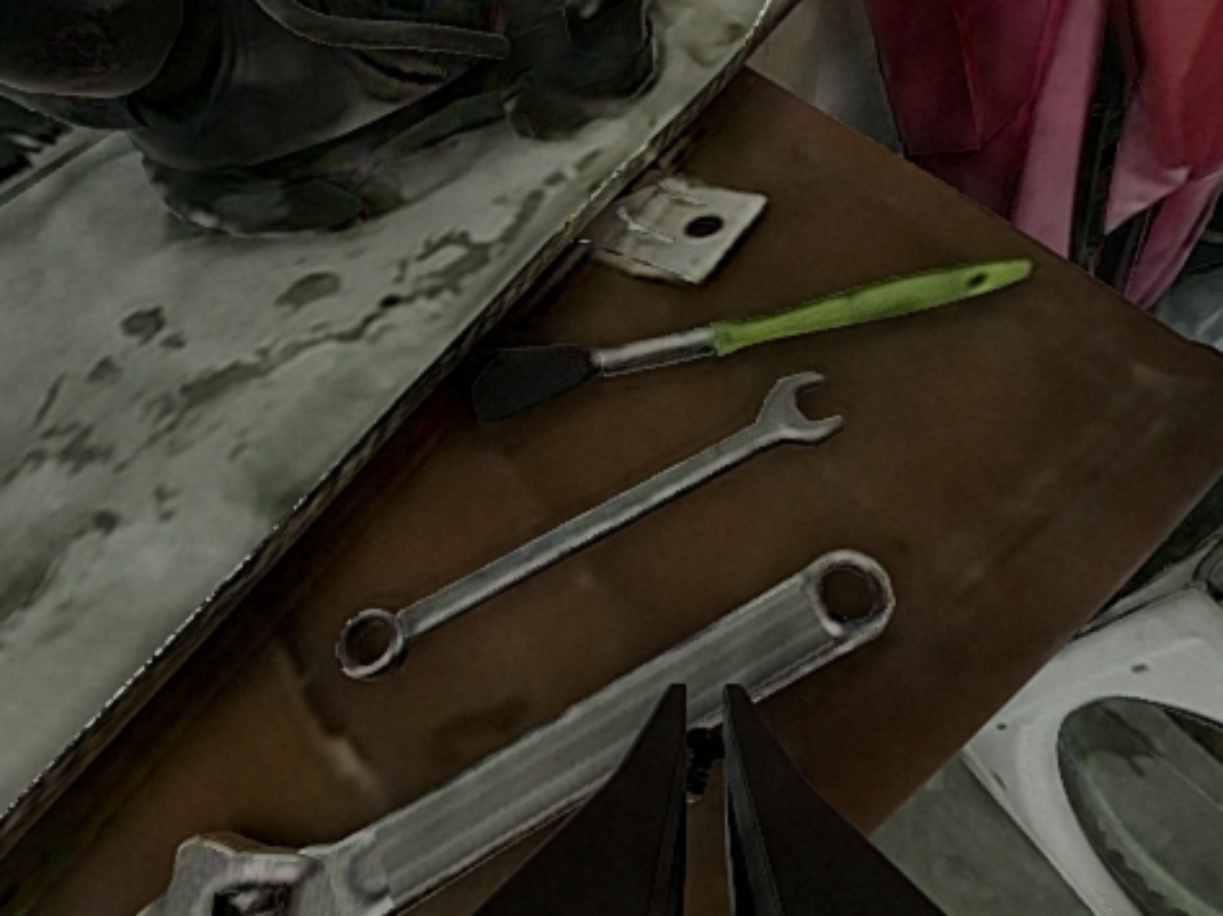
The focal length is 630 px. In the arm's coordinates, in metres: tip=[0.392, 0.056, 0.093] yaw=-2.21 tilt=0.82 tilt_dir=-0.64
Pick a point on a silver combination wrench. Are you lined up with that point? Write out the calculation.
Silver combination wrench: at (615, 514)
Where the gripper would land, going straight down: (703, 724)
Error right in the picture ≈ -0.022 m
Error up in the picture ≈ 0.048 m
Picture right, in the arm's axes = (cos(yaw), sin(yaw)) = (cos(-2.21), sin(-2.21)) = (-0.597, -0.803)
Picture up, in the arm's axes = (-sin(yaw), cos(yaw)) = (0.803, -0.597)
Move = error right * picture right + error up * picture up = -0.022 * (-0.597, -0.803) + 0.048 * (0.803, -0.597) = (0.052, -0.011) m
Goal = tip + move = (0.392, 0.056) + (0.052, -0.011) = (0.444, 0.045) m
Distance to move = sqrt(0.052^2 + (-0.011)^2) = 0.053 m
Lined up (within 0.02 m)? 0.053 >= 0.02, so no
